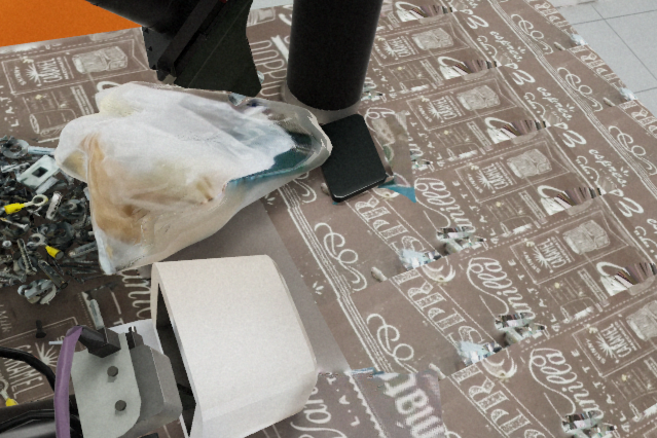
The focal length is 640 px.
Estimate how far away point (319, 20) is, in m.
0.64
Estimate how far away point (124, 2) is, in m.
0.42
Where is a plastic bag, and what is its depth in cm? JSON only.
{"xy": [218, 158], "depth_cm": 62.3}
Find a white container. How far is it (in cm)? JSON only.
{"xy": [240, 353], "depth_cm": 47.7}
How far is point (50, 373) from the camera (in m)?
0.37
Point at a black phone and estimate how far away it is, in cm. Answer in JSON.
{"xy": [354, 165], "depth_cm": 72.1}
